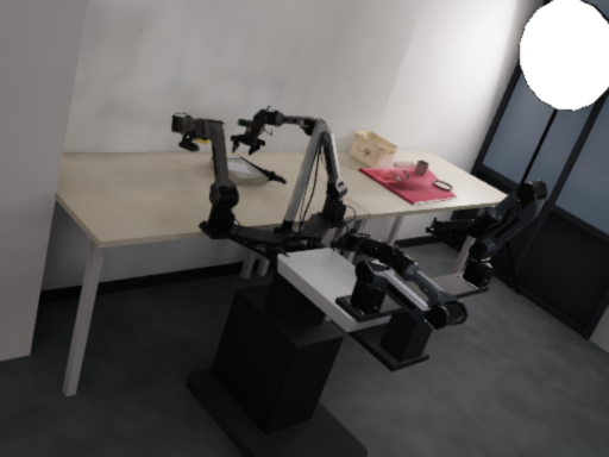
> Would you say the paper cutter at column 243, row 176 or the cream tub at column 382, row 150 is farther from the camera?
The cream tub
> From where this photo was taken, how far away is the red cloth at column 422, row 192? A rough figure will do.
12 feet
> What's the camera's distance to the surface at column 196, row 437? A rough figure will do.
9 feet
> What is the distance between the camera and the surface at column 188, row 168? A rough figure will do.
10 feet
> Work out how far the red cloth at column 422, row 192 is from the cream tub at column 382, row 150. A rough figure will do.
1 foot
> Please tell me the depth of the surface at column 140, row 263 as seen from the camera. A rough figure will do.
11 feet
